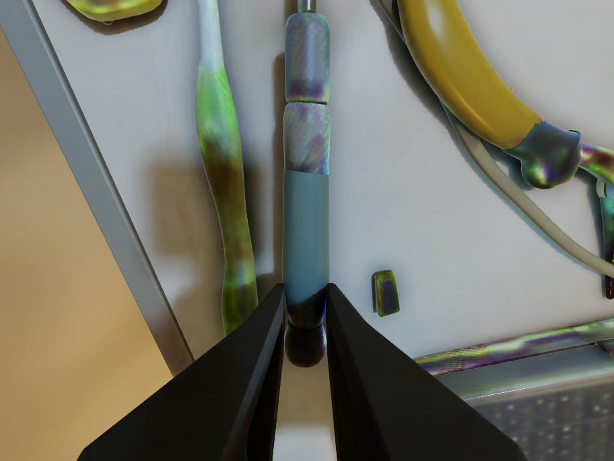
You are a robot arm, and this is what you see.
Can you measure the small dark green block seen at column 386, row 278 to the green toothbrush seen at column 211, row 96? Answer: I'd say 9.6cm.
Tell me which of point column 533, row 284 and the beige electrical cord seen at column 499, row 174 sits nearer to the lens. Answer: The closer one is the beige electrical cord seen at column 499, row 174.
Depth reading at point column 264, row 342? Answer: I'd say 6.9cm.
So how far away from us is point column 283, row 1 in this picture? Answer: It's roughly 10.0cm from the lens.
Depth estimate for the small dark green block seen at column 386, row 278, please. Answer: The depth is 12.7cm.
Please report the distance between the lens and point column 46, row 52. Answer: Looks like 10.2cm.
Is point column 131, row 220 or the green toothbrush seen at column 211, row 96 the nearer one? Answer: The green toothbrush seen at column 211, row 96 is the nearer one.
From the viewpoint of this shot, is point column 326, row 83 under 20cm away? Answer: Yes.
